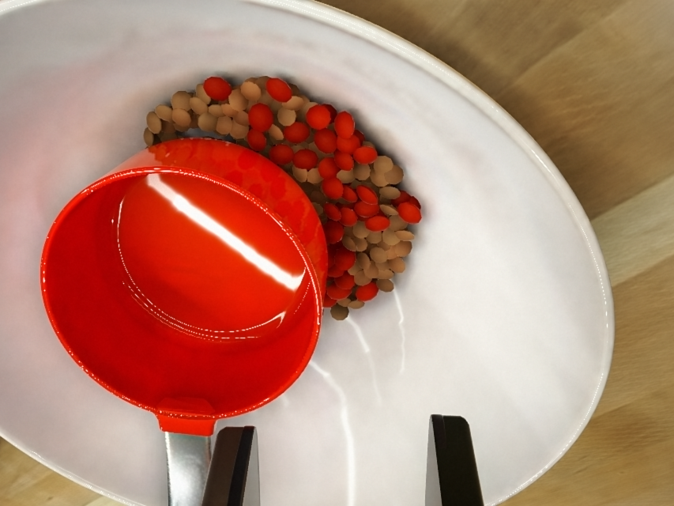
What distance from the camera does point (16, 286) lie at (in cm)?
22.3

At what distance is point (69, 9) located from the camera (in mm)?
144

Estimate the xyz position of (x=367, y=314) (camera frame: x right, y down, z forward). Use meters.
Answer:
(0.009, 0.019, 0.246)

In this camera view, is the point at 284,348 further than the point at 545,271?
Yes

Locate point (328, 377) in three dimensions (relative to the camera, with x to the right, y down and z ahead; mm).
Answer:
(-3, 40, 251)

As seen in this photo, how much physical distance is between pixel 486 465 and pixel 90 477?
0.388 ft

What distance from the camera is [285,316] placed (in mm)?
235

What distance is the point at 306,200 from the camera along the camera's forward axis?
212 millimetres

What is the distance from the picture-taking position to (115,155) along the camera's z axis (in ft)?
0.726

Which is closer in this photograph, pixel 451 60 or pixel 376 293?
pixel 451 60

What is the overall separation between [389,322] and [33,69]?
0.124 m

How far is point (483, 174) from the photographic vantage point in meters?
0.184

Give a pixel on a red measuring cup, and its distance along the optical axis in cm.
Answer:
[138, 286], 23.7 cm

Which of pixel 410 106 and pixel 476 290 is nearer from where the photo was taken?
pixel 410 106

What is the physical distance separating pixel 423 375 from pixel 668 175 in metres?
0.091

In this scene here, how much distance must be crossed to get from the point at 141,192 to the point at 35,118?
0.126 ft

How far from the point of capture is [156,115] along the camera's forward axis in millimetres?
211

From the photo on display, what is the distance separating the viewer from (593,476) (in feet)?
1.045
